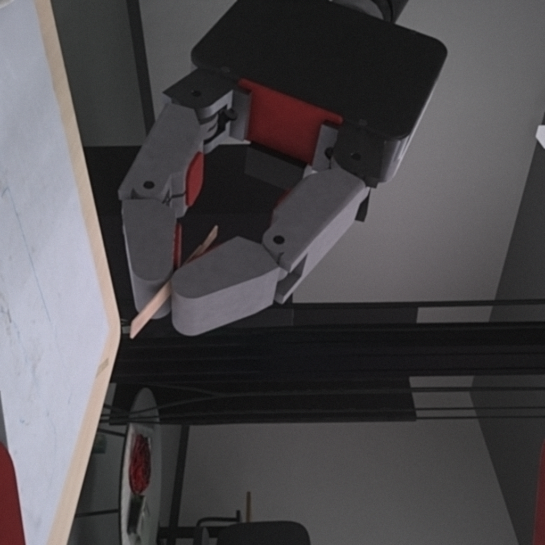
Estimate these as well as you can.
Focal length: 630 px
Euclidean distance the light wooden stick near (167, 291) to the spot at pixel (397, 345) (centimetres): 120.1
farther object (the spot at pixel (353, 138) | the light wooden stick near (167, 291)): spot at pixel (353, 138)
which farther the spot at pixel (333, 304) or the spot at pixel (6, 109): spot at pixel (333, 304)
